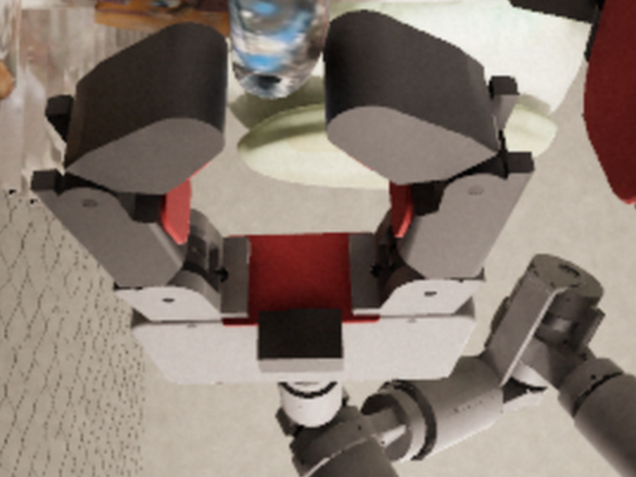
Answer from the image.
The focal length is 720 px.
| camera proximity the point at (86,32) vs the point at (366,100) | the point at (366,100) |
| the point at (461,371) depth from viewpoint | 694 mm |
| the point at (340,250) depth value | 372 mm |
